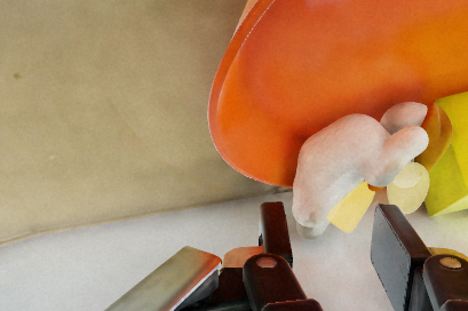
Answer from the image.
Centering the claw on the pale pink toy located at (375, 159) means moving it 0.7 inches to the right and 0.8 inches up.
To line the gripper up with the spot at pixel (247, 209), it needs to move 1.1 inches to the left.
To touch the spot at pixel (374, 144), the robot must shift its gripper 0.7 inches to the right, 1.0 inches up and 0.6 inches forward.
The distance from the camera to the spot at pixel (247, 209) is 9.1 inches.
